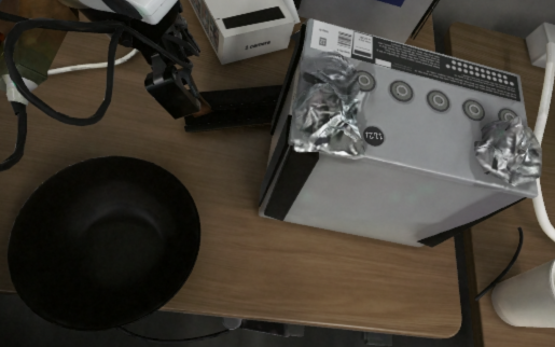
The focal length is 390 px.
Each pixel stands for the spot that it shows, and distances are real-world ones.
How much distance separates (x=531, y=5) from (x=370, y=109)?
659mm

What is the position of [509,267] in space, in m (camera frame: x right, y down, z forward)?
(0.314, 0.128, 0.519)

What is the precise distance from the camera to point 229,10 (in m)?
0.55

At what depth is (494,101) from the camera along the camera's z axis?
36.8cm

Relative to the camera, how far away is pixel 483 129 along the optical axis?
0.35 meters

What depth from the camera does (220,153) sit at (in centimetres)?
52.4

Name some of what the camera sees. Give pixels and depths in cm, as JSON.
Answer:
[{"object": "cup", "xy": [545, 289], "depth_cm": 41.3}, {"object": "black bowl", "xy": [60, 254], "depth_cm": 43.2}]

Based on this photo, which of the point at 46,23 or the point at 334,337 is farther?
the point at 334,337

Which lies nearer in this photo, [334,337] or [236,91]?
[236,91]

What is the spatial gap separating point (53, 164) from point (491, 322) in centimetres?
57.5

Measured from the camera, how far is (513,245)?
542 mm

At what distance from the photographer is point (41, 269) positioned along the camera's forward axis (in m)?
0.41

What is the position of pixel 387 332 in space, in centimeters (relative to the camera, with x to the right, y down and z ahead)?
(13.3, 19.2, 47.1)

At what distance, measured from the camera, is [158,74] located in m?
0.35

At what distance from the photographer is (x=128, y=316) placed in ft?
1.29

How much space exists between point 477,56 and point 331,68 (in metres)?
0.48

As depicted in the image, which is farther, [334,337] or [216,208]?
[334,337]

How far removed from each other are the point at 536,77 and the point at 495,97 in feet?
1.40
